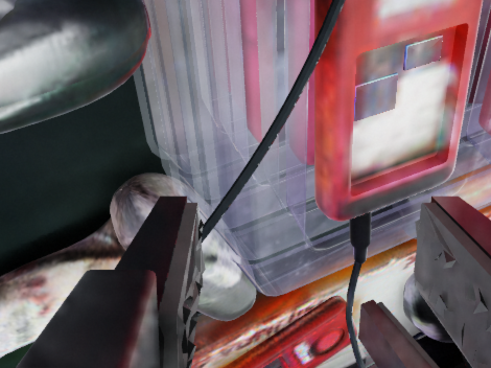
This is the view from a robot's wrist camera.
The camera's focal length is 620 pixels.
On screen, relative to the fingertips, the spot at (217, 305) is lower.
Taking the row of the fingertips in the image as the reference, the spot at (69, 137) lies above it.
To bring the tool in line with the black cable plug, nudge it right.
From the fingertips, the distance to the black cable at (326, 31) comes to 6.4 cm.
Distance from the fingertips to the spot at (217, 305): 18.3 cm.
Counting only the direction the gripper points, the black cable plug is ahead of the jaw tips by 10.1 cm.
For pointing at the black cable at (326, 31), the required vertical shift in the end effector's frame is up.
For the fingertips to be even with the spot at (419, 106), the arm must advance 9.5 cm.
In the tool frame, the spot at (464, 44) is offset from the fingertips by 5.5 cm right, 2.6 cm up and 8.9 cm forward.
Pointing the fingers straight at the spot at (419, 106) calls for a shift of 4.5 cm right and 0.7 cm up.
